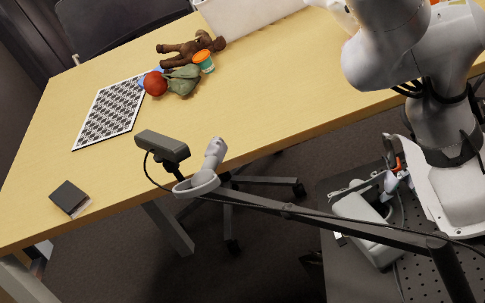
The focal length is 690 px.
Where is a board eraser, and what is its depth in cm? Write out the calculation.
Pixel: (70, 195)
Edge pixels: (60, 208), (80, 189)
Size in pixels = √((80 - 60)² + (208 - 189)²) = 28 px
Actual size ≈ 7.3 cm
Distance = focal length · actual size / size in pixels = 690 · 7.3 / 28 = 179.9 cm
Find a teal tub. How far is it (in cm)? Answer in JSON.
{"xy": [205, 65], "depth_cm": 199.8}
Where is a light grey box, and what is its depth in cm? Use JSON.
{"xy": [357, 208], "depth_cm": 140.1}
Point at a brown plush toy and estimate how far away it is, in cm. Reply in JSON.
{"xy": [201, 42], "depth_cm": 207.3}
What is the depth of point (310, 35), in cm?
190.8
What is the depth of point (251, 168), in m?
3.348
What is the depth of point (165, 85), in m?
2.031
